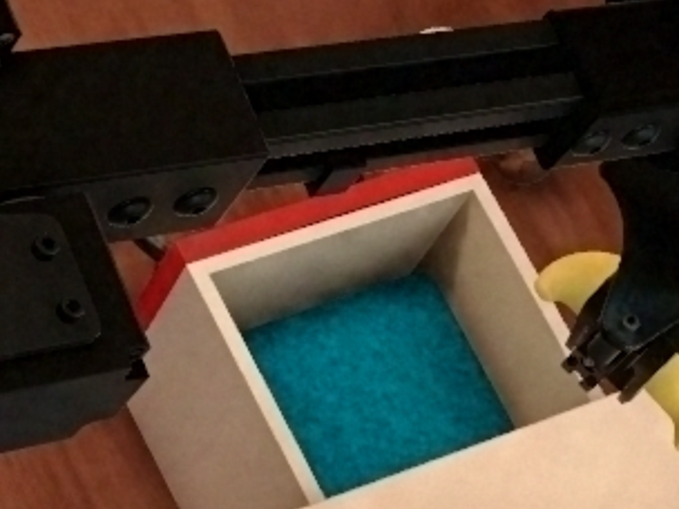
the spot at (400,155) further than 30 cm from cam
(Y/N)

Y

Checking: how far is the spot at (336,132) from the spot at (365,222)? [centimetres] Just the number.

36.3

The spot at (651,179) to the spot at (233,173), how far? [centimetres] Just the number.

21.3

How far away from the viewer does the spot at (336,132) sit? [centimetres] Just the number.

51.7

